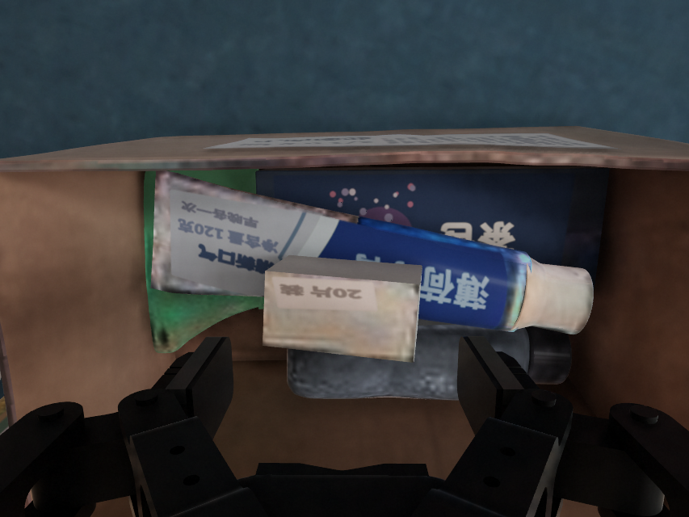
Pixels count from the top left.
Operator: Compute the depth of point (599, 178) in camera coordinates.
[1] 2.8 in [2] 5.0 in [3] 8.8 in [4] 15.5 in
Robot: [3] 8.8 in
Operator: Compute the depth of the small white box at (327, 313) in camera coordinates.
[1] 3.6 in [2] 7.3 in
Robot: [2] 7.3 in
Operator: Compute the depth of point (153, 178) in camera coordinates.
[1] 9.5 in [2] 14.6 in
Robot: [1] 9.5 in
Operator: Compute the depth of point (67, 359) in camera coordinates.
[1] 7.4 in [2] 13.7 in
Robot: [1] 7.4 in
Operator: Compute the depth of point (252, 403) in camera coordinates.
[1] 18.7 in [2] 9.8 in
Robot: [2] 9.8 in
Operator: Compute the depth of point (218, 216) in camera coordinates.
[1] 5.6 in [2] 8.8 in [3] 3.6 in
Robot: [2] 8.8 in
